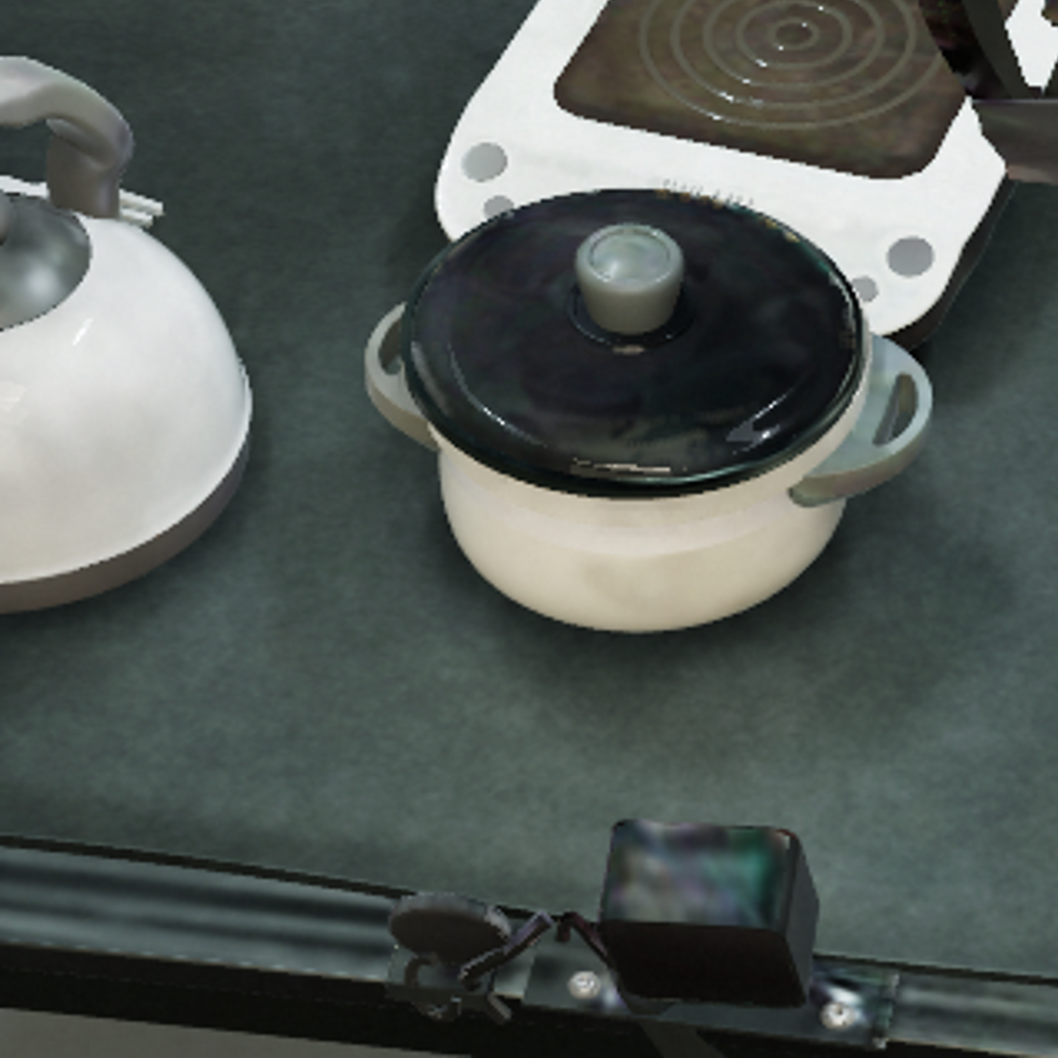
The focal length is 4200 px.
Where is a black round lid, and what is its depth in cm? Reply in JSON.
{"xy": [734, 366], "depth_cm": 104.9}
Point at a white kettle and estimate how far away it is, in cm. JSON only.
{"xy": [107, 465], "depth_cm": 107.7}
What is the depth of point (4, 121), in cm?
106.0
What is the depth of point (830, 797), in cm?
104.1
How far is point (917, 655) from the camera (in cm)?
107.8
